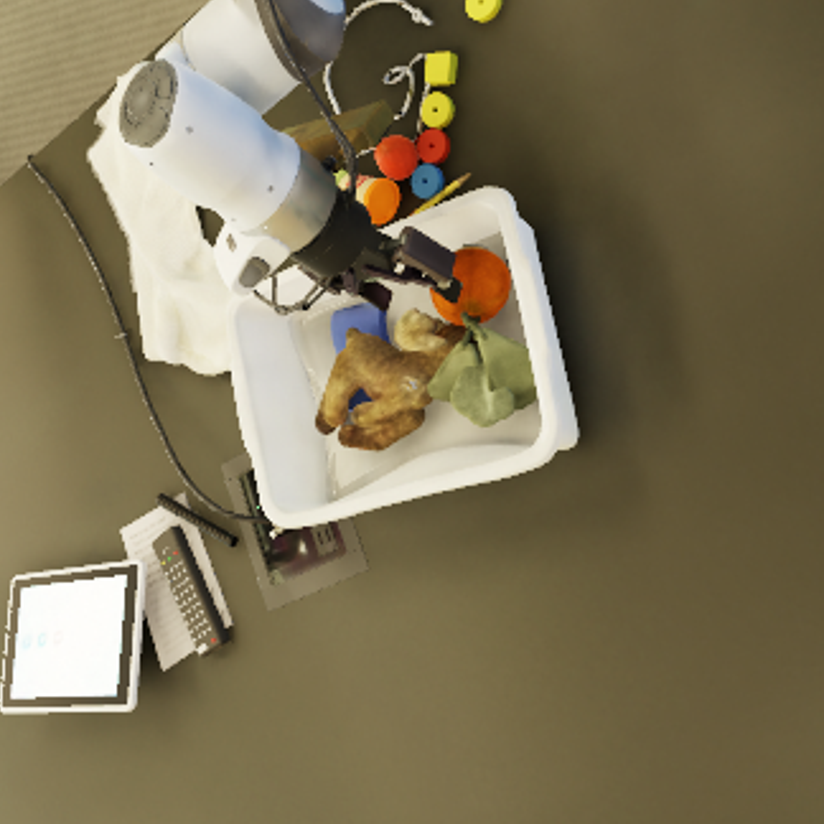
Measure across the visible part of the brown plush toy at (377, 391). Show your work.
True size: about 16.9 cm
Opposite edges: (351, 447), (416, 309)
Apparent size = sqrt((416 - 351)^2 + (447 - 309)^2) = 153 px
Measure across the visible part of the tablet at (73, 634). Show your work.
True size: about 19.2 cm
Opposite edges: (73, 567), (73, 712)
Apparent size = 712 - 567 = 145 px
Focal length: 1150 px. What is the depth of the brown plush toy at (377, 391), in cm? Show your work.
Depth = focal length * true size / apparent size = 1150 * 16.9 / 153 = 127.0 cm
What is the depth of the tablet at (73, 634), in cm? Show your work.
Depth = focal length * true size / apparent size = 1150 * 19.2 / 145 = 152.3 cm
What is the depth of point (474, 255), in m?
1.118
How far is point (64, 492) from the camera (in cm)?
161.1
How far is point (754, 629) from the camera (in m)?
1.036
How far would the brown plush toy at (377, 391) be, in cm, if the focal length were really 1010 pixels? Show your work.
Depth = focal length * true size / apparent size = 1010 * 16.9 / 153 = 111.6 cm
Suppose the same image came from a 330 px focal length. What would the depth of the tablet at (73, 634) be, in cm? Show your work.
Depth = focal length * true size / apparent size = 330 * 19.2 / 145 = 43.7 cm
